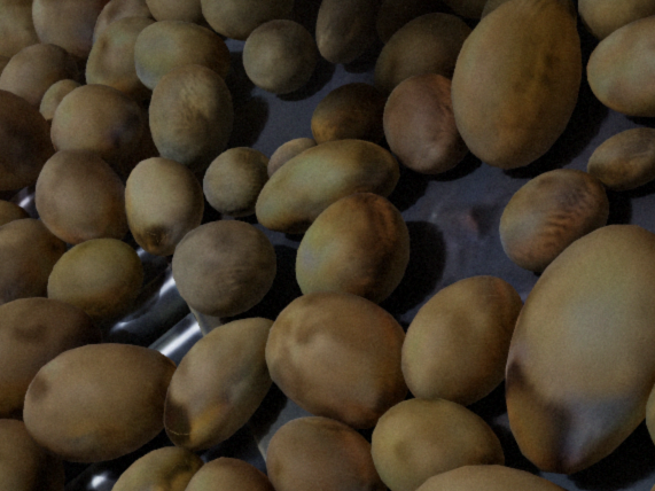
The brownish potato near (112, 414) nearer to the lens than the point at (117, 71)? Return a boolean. True
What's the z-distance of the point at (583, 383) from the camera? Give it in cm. Roughly 27 cm.
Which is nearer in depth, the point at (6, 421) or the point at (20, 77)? Looks like the point at (6, 421).
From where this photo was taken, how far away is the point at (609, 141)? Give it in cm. The camera is 33 cm from the point at (609, 141).
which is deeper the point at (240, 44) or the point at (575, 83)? It's the point at (240, 44).
